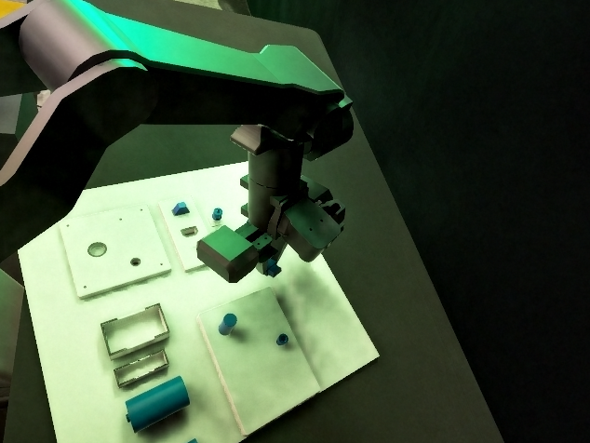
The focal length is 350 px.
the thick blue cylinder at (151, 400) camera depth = 36.3 centimeters
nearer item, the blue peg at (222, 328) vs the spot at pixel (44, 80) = The spot at pixel (44, 80)
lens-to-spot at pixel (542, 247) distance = 79.3 centimeters
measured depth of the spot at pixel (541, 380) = 80.6 centimeters
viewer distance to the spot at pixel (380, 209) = 68.1 centimeters
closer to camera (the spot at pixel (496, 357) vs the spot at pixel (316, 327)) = The spot at pixel (316, 327)
